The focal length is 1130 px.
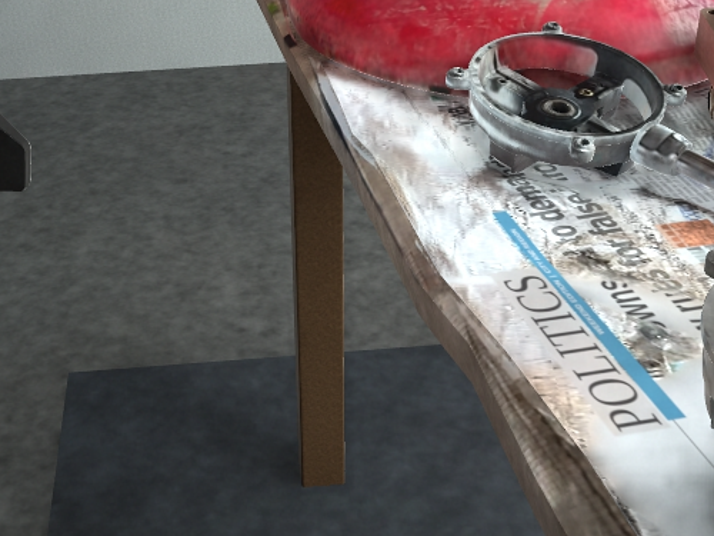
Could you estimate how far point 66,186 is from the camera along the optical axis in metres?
1.934

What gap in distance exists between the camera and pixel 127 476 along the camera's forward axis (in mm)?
1353

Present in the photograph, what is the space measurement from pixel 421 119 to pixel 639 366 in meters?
0.184

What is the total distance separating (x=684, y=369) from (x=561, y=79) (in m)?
0.188

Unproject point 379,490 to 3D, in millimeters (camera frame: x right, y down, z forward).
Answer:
(24, 256, 1341)

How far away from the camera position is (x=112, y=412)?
1446 millimetres

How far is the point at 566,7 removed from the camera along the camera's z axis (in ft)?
1.699

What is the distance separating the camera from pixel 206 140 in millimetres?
2077

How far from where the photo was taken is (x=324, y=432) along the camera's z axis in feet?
4.270

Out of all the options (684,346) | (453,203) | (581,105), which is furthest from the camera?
(581,105)

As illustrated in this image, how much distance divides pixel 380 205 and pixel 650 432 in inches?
6.20

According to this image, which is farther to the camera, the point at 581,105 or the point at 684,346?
the point at 581,105

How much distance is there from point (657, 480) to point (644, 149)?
0.529ft

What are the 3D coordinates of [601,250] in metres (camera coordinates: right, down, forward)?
(0.089, -0.007, 0.420)

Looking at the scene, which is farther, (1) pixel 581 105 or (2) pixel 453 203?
(1) pixel 581 105

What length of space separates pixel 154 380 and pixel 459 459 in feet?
1.349

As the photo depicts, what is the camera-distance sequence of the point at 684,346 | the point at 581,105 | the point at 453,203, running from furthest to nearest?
the point at 581,105 > the point at 453,203 > the point at 684,346

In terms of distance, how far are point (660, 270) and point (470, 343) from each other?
0.078 meters

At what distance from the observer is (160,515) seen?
1304 millimetres

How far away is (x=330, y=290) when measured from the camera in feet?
3.919

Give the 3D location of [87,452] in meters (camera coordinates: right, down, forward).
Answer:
(-0.329, 0.224, 1.386)

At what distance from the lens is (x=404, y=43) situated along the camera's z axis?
52.7 centimetres

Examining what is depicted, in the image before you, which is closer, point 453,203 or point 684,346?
point 684,346
